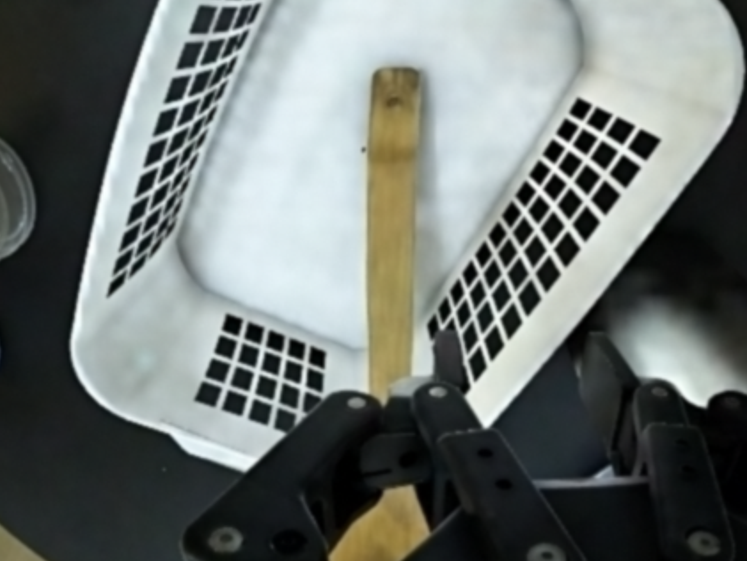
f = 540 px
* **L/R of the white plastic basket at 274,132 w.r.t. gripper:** left
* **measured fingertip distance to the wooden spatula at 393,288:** 4.0 inches
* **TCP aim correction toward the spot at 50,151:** 10.2 inches left, 2.6 inches up
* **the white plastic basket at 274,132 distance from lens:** 11.0 inches
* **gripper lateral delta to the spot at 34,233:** 11.5 inches left
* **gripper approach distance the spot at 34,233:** 5.3 inches
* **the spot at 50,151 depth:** 10.7 inches
